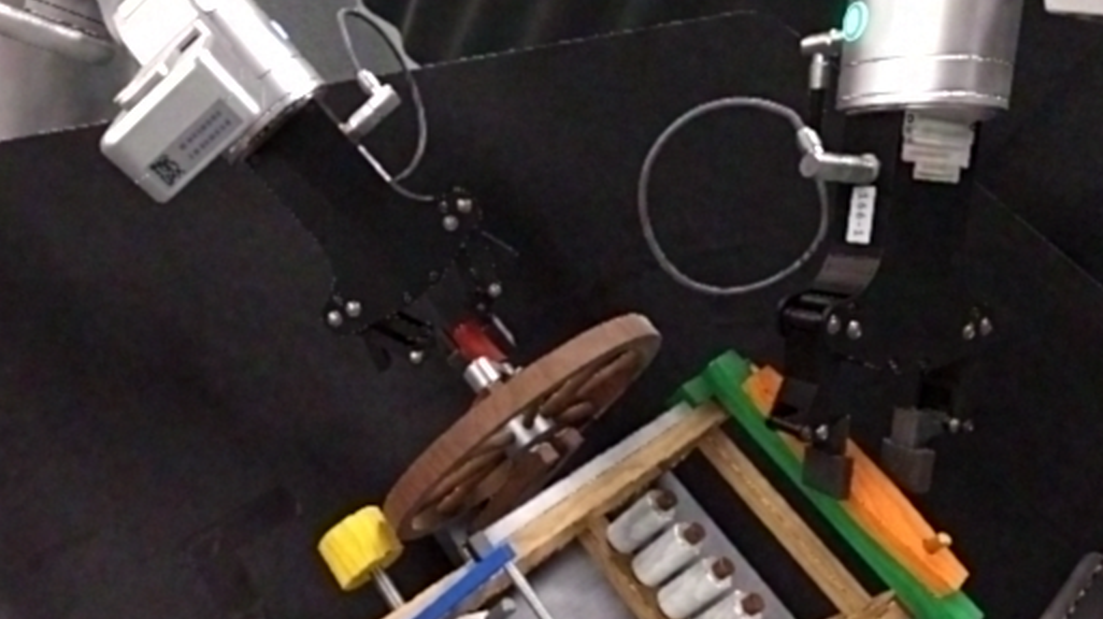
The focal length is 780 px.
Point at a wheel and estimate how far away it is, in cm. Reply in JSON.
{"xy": [407, 512], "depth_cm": 28.5}
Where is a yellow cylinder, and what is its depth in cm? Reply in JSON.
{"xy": [373, 546], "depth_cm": 30.4}
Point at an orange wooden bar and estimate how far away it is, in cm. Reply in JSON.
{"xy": [891, 529], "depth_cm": 30.8}
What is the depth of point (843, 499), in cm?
30.5
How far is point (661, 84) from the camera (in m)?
0.720
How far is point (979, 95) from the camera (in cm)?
27.4
